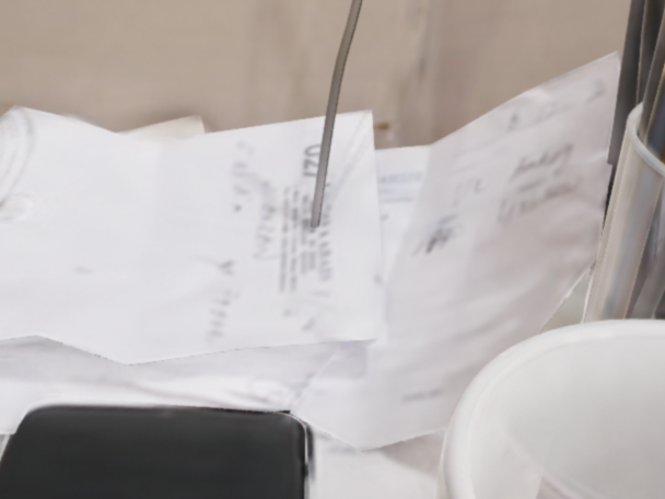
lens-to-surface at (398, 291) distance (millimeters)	296
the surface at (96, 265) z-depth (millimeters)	310
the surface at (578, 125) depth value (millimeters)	284
